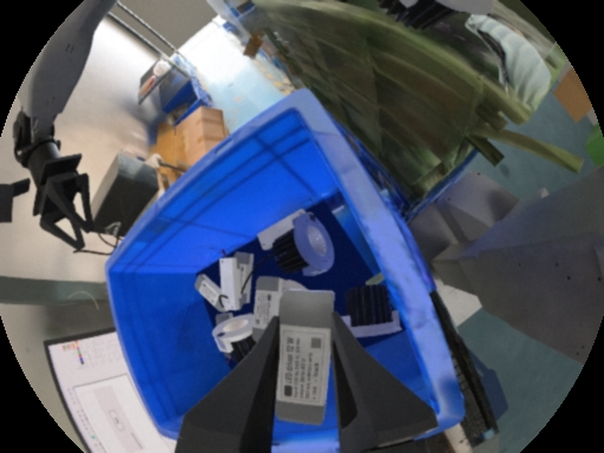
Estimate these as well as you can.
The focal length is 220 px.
If you stretched a string from the white driver box seen at <299, 367> straight to point <359, 39>, how long would it be in mm? 326 millimeters
Depth reading at the white driver box seen at <299, 367> in mm? 106 millimeters
How long would a straight line from the led light seen at <295, 256> to point <321, 44> be in mm? 335 millimeters
How far does the camera sit from the led light seen at <295, 256> in mm? 293 millimeters
